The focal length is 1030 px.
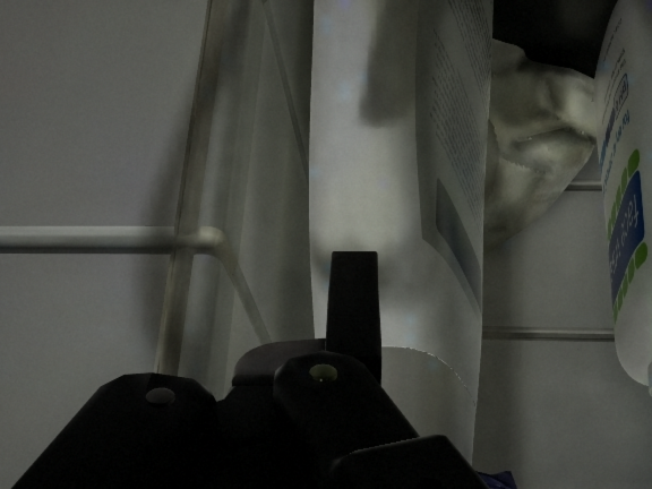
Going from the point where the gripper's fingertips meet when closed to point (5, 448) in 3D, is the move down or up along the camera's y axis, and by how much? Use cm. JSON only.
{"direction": "down", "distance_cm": 2.8}

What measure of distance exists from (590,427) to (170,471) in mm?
342

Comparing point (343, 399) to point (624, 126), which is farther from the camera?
point (624, 126)

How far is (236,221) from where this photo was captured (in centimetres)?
22.4

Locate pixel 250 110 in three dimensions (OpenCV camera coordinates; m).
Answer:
(-0.017, -0.031, 0.239)

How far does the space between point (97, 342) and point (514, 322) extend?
27.6cm

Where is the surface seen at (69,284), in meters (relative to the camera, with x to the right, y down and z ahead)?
(-0.052, 0.008, 0.210)

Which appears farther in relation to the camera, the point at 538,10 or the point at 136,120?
the point at 538,10

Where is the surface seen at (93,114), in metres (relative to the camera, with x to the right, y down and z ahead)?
(-0.051, -0.028, 0.228)

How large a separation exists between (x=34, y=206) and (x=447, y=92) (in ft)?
0.341

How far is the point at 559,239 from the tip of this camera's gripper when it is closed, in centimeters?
30.1

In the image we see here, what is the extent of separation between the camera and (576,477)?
0.415m

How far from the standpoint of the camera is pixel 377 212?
0.731ft

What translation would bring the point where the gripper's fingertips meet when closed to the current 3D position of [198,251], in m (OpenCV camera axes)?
(-0.058, -0.009, 0.038)

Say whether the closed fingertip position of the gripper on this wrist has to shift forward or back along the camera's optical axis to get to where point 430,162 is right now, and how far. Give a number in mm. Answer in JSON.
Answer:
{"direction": "forward", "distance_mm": 65}

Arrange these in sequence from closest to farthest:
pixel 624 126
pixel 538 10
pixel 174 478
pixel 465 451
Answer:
pixel 174 478 < pixel 465 451 < pixel 624 126 < pixel 538 10

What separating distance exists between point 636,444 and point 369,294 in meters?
0.305

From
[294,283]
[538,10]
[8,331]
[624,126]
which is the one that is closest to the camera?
[8,331]

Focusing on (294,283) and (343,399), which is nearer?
(343,399)

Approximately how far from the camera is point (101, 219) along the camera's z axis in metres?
0.216

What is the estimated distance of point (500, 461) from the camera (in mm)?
421

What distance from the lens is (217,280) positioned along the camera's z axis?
0.209 m

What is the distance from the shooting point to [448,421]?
0.745 ft

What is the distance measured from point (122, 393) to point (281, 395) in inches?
0.70

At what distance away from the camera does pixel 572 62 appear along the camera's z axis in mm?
444

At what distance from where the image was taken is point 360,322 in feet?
0.460

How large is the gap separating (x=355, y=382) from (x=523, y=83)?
1.120ft
